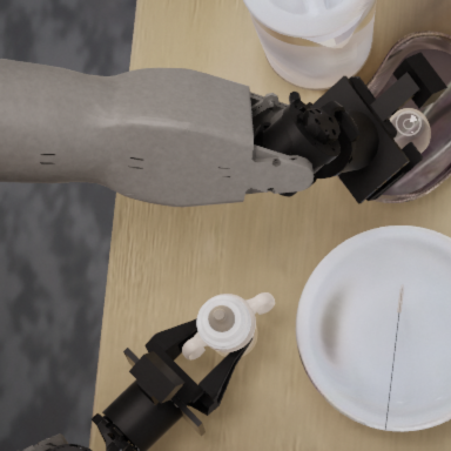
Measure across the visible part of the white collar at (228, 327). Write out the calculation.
Physical size ~ 5.1 cm
Edges: (204, 303), (242, 341)
Size in pixels = sqrt((242 - 204)**2 + (341 - 303)**2) = 54 px
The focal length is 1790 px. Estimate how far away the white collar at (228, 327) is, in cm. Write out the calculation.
Depth = focal length * physical size / size in pixels = 1790 * 5.1 / 54 = 169.1 cm
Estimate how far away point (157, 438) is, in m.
1.714
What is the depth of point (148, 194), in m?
1.542
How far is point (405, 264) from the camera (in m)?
1.780
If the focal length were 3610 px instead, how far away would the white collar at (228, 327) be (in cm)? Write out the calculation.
Depth = focal length * physical size / size in pixels = 3610 * 5.1 / 54 = 340.9 cm
